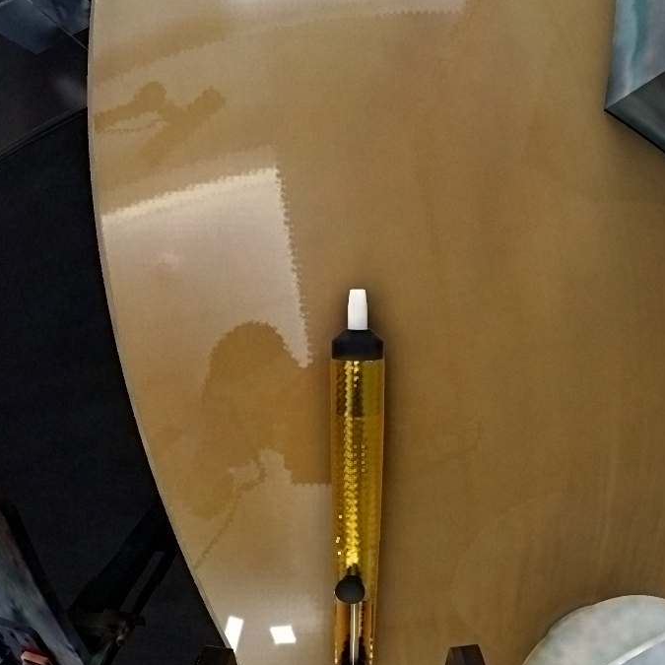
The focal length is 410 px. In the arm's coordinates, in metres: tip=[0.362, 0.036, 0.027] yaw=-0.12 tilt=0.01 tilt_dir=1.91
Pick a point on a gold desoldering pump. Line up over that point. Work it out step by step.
Gold desoldering pump: pixel (356, 446)
Going straight down, the gripper lands at: (341, 549)
Error right in the picture ≈ 0.005 m
Error up in the picture ≈ 0.044 m
Picture right, in the arm's axes = (cos(yaw), sin(yaw)) = (cos(-0.12), sin(-0.12)) = (0.993, -0.120)
Picture up, in the arm's axes = (-sin(yaw), cos(yaw)) = (0.120, 0.993)
Move = error right × picture right + error up × picture up = 0.005 × (0.993, -0.120) + 0.044 × (0.120, 0.993) = (0.010, 0.043) m
Target = tip + move = (0.362, 0.036) + (0.010, 0.043) = (0.372, 0.079) m
Distance to move = √(0.010² + 0.043²) = 0.044 m
Lined up already (within 0.02 m)? 0.044 ≥ 0.02, so no
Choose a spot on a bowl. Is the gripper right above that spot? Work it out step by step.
Bowl: pixel (614, 658)
Going straight down, the gripper lands at: (341, 549)
Error right in the picture ≈ 0.108 m
Error up in the picture ≈ -0.036 m
Picture right, in the arm's axes = (cos(yaw), sin(yaw)) = (cos(-0.12), sin(-0.12)) = (0.993, -0.120)
Picture up, in the arm's axes = (-sin(yaw), cos(yaw)) = (0.120, 0.993)
Move = error right × picture right + error up × picture up = 0.108 × (0.993, -0.120) + (-0.036) × (0.120, 0.993) = (0.103, -0.049) m
Target = tip + move = (0.362, 0.036) + (0.103, -0.049) = (0.465, -0.013) m
Distance to move = √(0.103² + (-0.049)²) = 0.114 m
Lined up (within 0.02 m)? 0.114 ≥ 0.02, so no
